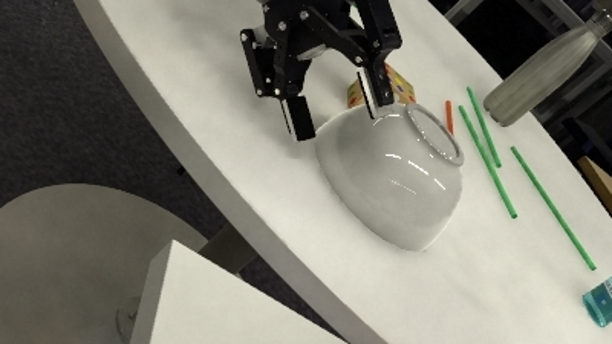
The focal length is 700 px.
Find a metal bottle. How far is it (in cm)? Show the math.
Location: (530, 94)
Edges: (491, 117), (598, 26)
Size in pixels = sqrt((598 - 491)**2 + (117 - 26)**2) = 140 px
True size ~ 22.7 cm
Depth = focal length * true size / size in pixels = 700 * 22.7 / 140 = 113.5 cm
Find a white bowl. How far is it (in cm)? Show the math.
Location: (375, 167)
Edges: (342, 113), (449, 220)
Size in pixels = sqrt((449 - 342)**2 + (220 - 113)**2) = 151 px
True size ~ 13.7 cm
Depth = focal length * true size / size in pixels = 700 * 13.7 / 151 = 63.5 cm
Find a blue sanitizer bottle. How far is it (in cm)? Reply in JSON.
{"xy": [606, 297], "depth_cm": 86.3}
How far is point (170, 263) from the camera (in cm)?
40.5
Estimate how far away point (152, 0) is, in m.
0.609
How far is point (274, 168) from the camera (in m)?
0.560
